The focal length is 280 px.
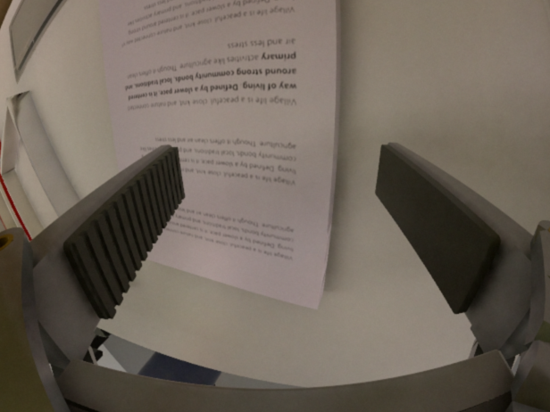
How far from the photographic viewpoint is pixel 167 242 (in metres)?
0.261

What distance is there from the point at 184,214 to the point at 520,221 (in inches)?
11.14

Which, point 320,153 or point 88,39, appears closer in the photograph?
point 320,153

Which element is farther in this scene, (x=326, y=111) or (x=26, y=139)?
(x=26, y=139)

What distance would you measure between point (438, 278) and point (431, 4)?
17.0 cm

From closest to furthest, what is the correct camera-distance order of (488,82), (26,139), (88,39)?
(488,82) < (88,39) < (26,139)

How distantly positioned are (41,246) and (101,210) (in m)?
0.016

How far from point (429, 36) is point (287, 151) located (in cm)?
12.4

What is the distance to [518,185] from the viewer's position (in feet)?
0.473

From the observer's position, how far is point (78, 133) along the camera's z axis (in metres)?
0.289

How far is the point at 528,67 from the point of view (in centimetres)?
11.0

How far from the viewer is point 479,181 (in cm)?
15.7

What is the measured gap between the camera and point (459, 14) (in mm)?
116

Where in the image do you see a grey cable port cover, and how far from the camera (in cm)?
(54,14), 22.3 cm

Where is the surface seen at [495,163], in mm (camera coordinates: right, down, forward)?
(154, -29, 147)

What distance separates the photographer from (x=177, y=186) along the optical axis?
0.094 metres

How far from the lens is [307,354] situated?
0.301 meters

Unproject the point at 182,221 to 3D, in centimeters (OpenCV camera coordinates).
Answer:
(-8.4, 1.4, 24.2)
